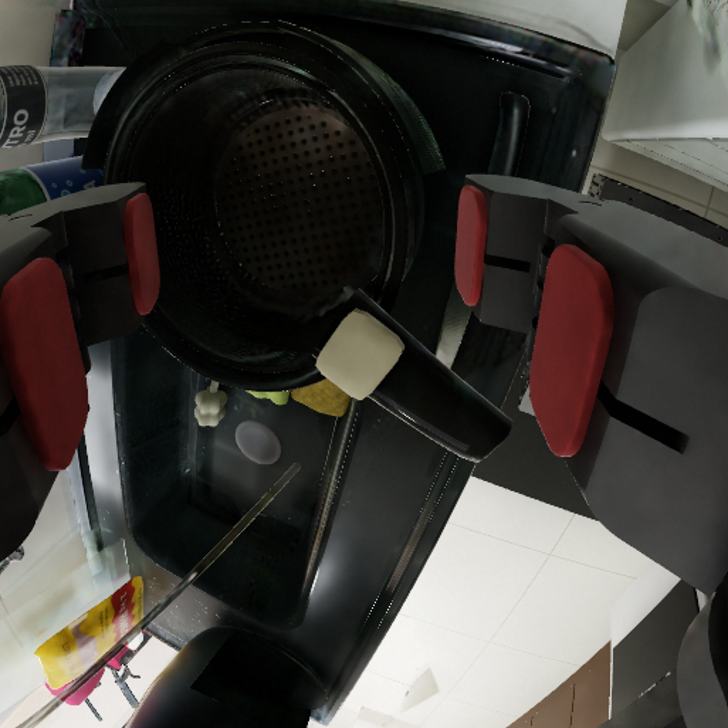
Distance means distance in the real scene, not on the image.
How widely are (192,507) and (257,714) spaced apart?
1.352ft

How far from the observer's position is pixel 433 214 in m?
0.361

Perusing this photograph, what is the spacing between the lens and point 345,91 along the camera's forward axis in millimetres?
235

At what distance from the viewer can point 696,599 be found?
115.7 cm

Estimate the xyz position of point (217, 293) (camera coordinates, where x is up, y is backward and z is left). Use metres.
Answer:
(0.059, -0.400, 0.121)

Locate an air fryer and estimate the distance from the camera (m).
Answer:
(249, 710), 0.747 m

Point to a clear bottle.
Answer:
(77,98)

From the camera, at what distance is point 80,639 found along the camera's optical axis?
62.1cm

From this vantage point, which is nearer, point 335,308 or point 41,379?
point 41,379

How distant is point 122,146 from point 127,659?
70.81 inches

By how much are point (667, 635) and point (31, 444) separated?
1.731 m

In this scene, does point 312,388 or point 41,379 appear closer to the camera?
point 41,379

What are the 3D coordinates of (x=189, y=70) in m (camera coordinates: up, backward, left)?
(0.183, -0.261, 0.107)

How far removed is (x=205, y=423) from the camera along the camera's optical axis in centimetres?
63.4

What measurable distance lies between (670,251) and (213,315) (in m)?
0.355

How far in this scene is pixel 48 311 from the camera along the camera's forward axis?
7.2 centimetres

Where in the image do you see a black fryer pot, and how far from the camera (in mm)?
(376,98), 234 mm

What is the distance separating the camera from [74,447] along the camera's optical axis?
79mm

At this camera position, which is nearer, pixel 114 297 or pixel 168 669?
pixel 114 297

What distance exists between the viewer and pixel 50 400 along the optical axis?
70 millimetres
